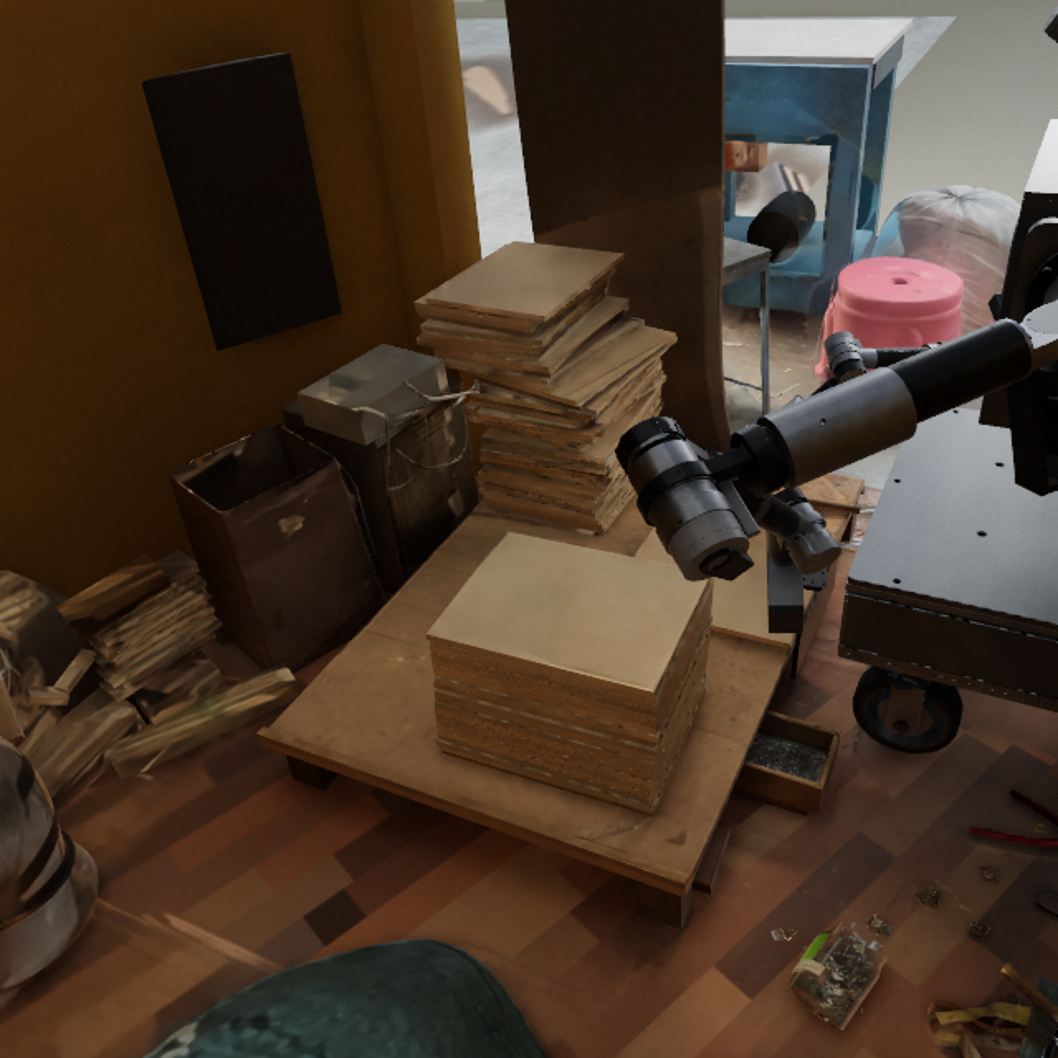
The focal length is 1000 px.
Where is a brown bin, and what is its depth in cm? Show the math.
Pixel: (265, 557)
Edges: (240, 440), (317, 659)
Span in pixels = √((317 - 240)² + (659 - 440)²) = 232 px
Actual span ≈ 41.7 cm
Distance from the camera = focal length · actual span / span in pixels = 1000 · 41.7 / 232 = 179.7 cm
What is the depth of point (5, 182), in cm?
153.1
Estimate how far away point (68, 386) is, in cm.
171.4
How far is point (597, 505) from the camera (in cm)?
185.8
